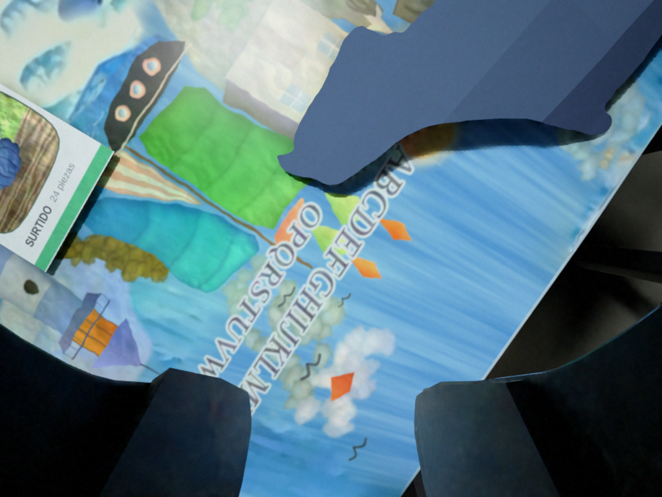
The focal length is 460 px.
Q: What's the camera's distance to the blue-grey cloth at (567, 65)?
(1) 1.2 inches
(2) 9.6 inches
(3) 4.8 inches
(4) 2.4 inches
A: (2) 9.6 inches
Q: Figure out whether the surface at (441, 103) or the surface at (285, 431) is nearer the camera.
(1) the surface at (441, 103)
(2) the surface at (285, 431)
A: (1) the surface at (441, 103)
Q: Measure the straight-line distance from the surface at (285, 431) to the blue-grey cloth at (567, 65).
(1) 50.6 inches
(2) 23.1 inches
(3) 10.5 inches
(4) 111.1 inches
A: (3) 10.5 inches
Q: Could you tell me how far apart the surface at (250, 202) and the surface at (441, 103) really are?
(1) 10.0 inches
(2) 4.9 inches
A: (2) 4.9 inches
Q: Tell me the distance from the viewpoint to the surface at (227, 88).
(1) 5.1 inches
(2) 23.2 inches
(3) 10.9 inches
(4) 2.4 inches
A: (3) 10.9 inches
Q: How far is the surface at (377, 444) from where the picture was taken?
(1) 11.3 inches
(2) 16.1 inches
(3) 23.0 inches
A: (1) 11.3 inches
